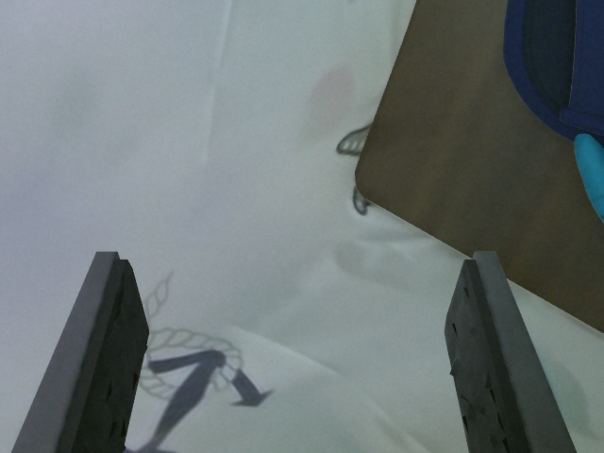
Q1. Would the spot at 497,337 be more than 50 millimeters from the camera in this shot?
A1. Yes.

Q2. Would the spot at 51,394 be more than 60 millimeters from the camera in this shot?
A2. Yes.

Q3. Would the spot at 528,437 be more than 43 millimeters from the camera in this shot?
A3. Yes.

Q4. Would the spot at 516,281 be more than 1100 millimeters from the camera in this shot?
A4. No.

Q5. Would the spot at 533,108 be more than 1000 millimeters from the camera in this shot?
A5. No.

